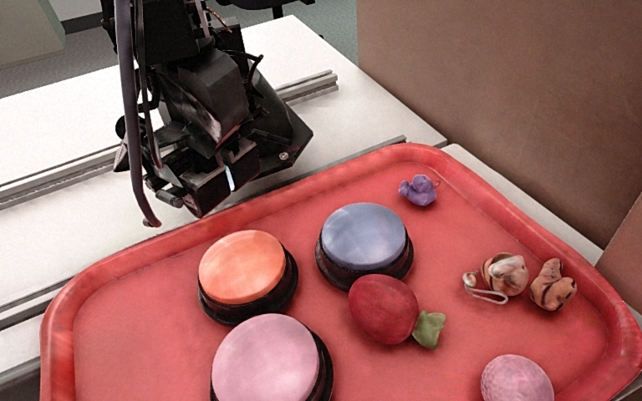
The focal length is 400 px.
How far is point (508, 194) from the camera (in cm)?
41.5
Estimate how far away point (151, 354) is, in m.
0.32
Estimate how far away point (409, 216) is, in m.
0.40
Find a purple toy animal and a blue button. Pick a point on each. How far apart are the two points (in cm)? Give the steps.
Purple toy animal: pixel (414, 192), depth: about 39.5 cm
Blue button: pixel (379, 232), depth: about 33.0 cm
Gap in the image plane: about 5.6 cm
Depth gap = 39.5 - 33.0 = 6.5 cm
Distance = sqrt(gap in the image plane^2 + depth gap^2) = sqrt(5.6^2 + 6.5^2) = 8.6 cm
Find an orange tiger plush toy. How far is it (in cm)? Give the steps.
Location: (507, 281)
Opposite edges: (473, 295), (524, 262)
Apparent span = sqrt((524 - 473)^2 + (295 - 262)^2) = 61 px
True span: about 4.6 cm
Distance from the camera = focal length * true span / apparent span = 400 * 4.6 / 61 = 30.2 cm
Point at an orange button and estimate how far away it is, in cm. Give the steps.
Location: (253, 261)
Opposite edges: (197, 291), (295, 260)
Apparent span = sqrt((295 - 197)^2 + (291 - 260)^2) = 103 px
True span: about 8.8 cm
Distance from the camera = focal length * true span / apparent span = 400 * 8.8 / 103 = 34.2 cm
